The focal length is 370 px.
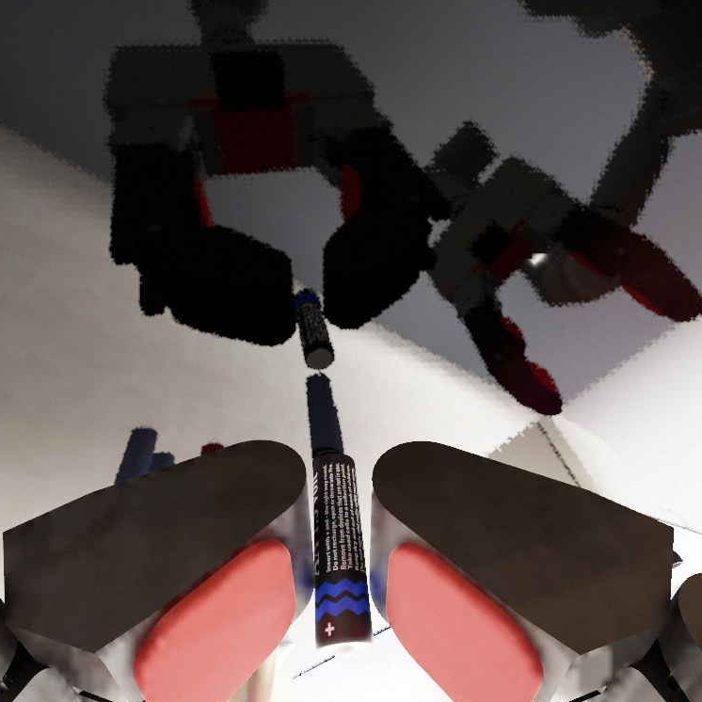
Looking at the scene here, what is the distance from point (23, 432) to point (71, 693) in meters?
0.095

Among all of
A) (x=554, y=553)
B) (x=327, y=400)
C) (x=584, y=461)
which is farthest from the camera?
(x=584, y=461)

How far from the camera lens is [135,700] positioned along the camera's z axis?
0.060m

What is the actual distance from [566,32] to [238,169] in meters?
0.075

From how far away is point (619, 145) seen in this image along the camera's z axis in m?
0.095

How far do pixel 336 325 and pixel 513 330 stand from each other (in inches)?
2.49

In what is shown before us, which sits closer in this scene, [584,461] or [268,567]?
[268,567]

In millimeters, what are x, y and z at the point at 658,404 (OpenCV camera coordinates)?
(146, 25, 178)

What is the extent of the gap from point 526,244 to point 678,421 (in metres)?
0.157

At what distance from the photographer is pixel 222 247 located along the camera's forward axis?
0.097m

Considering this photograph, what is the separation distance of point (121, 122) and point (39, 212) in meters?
0.030

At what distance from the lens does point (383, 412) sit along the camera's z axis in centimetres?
15.1

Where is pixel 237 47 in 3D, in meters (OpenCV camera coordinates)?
(-0.022, -0.058, 0.072)

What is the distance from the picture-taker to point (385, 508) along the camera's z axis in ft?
0.244

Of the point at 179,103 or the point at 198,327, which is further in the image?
the point at 198,327

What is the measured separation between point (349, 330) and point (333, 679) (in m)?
0.609

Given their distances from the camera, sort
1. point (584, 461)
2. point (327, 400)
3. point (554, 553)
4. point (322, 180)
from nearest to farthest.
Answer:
point (554, 553)
point (322, 180)
point (327, 400)
point (584, 461)

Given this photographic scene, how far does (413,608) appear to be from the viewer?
0.074m

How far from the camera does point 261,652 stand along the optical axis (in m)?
0.079

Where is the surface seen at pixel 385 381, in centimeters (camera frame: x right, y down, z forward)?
(1.3, 1.2, 13.9)

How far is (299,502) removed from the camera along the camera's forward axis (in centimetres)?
7.8

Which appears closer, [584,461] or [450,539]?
[450,539]

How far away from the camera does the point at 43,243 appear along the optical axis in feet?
0.294
